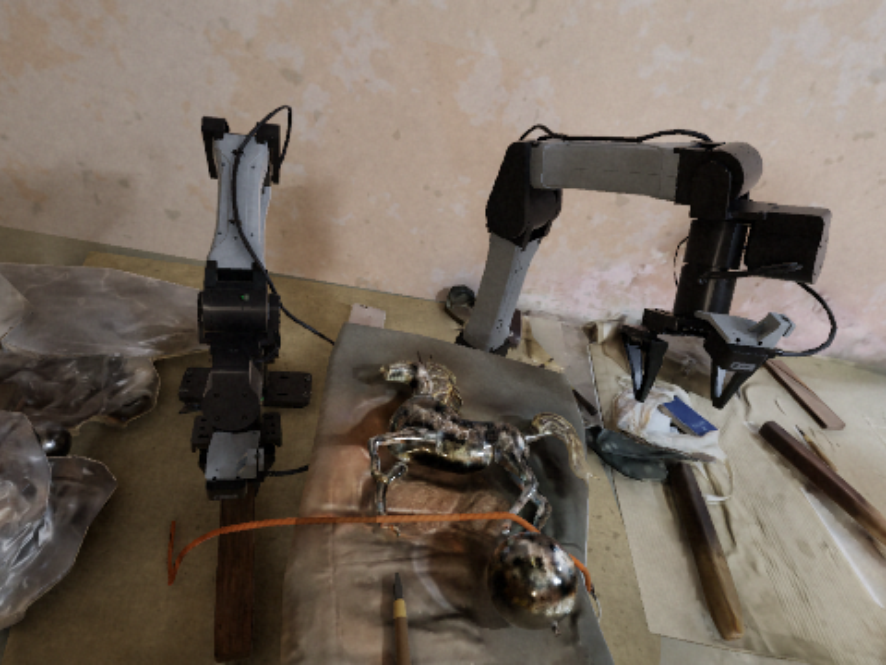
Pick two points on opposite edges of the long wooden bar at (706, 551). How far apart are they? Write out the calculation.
Real size ≈ 27.7 cm
Opposite edges: (677, 464), (736, 640)
Apparent size = √((736 - 677)² + (640 - 464)²) = 186 px
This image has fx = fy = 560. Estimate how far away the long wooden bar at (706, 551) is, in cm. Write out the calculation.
Depth = focal length · real size / apparent size = 560 · 27.7 / 186 = 83.4 cm
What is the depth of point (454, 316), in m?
1.172
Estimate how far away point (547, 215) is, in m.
0.744
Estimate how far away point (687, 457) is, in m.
0.947
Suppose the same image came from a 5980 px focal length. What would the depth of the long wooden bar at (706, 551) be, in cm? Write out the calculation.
Depth = focal length · real size / apparent size = 5980 · 27.7 / 186 = 890.6 cm
